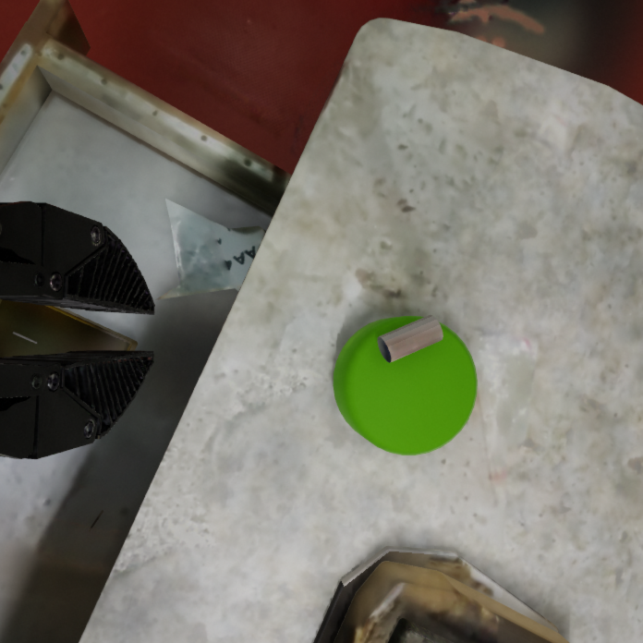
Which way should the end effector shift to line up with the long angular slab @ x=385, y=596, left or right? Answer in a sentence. That's right.
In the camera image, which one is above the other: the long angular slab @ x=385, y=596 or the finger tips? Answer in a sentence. The finger tips appear above the long angular slab @ x=385, y=596 in the camera image.
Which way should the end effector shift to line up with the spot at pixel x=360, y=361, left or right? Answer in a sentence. That's right.
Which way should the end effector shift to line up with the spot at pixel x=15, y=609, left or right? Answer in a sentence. That's left.
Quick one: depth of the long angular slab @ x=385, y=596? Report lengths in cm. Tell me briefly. About 20.7 centimeters.
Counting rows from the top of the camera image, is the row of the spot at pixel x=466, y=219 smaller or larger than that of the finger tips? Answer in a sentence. The row number is smaller for the spot at pixel x=466, y=219.
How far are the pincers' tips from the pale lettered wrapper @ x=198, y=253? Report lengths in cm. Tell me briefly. roughly 25.7 centimeters
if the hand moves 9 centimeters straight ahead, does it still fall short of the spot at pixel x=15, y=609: yep
